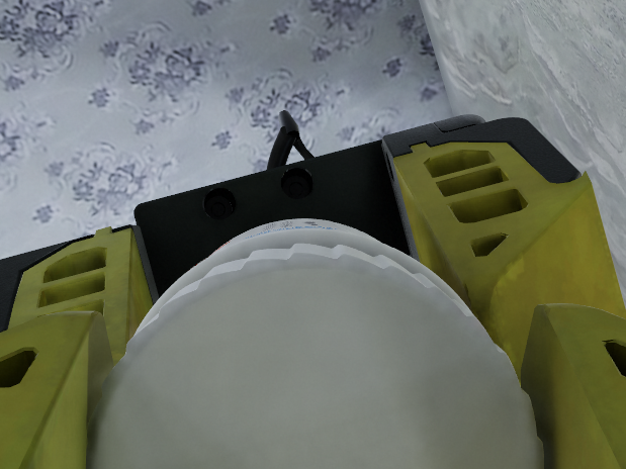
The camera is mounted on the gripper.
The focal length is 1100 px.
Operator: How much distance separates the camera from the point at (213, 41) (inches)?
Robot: 28.4 in
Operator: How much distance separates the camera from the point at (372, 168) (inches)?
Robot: 8.5 in
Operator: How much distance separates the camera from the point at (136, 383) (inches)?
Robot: 3.7 in
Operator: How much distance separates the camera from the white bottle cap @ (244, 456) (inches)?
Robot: 3.8 in
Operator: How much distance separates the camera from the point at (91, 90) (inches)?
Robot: 27.9 in
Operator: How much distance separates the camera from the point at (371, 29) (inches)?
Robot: 29.4 in
